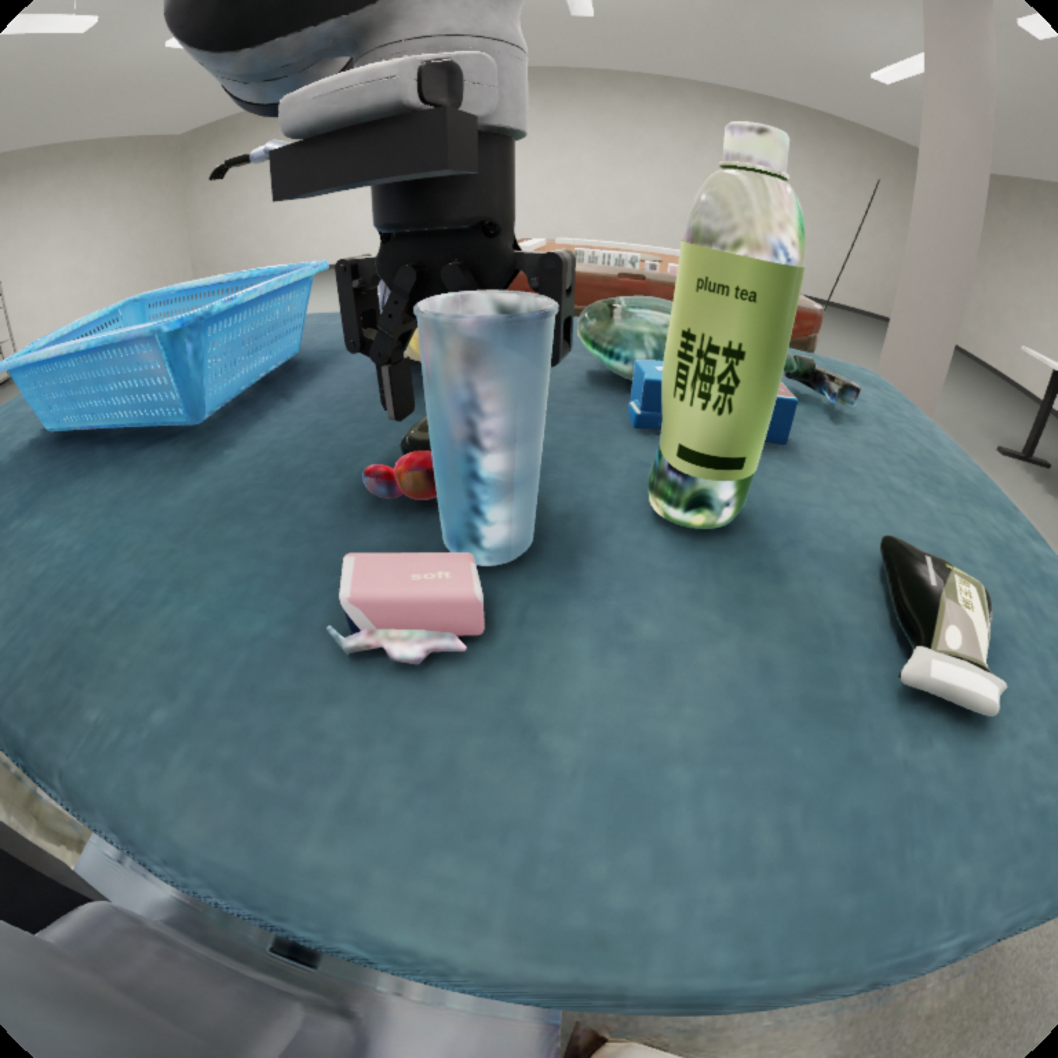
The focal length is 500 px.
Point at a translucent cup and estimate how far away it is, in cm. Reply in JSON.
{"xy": [507, 345], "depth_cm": 16.7}
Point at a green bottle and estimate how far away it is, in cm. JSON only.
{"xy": [761, 214], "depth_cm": 16.1}
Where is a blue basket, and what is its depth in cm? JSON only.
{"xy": [177, 365], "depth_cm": 30.4}
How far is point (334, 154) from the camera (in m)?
0.149
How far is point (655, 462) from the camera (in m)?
0.265
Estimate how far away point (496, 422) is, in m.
0.185
